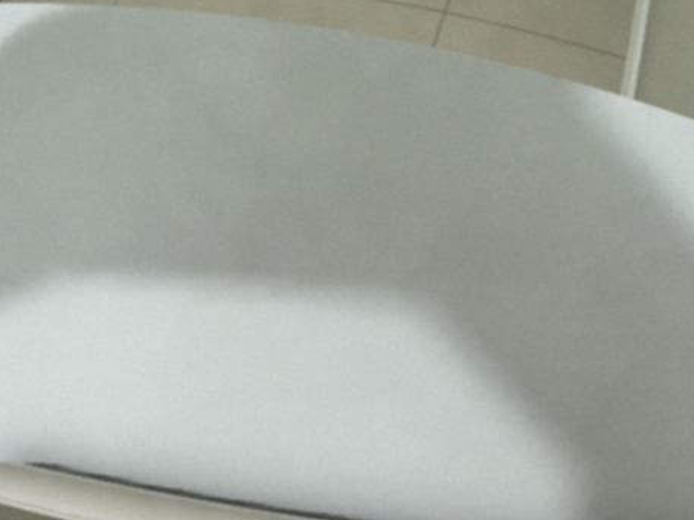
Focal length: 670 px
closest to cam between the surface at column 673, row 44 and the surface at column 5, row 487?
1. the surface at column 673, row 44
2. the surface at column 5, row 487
2. the surface at column 5, row 487
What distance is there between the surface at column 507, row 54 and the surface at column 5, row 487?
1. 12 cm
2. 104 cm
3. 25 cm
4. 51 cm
2. 104 cm
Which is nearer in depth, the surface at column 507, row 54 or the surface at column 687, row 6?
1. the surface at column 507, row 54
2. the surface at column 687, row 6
2. the surface at column 687, row 6
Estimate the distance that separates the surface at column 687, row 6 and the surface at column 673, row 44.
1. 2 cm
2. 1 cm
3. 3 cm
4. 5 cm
4. 5 cm
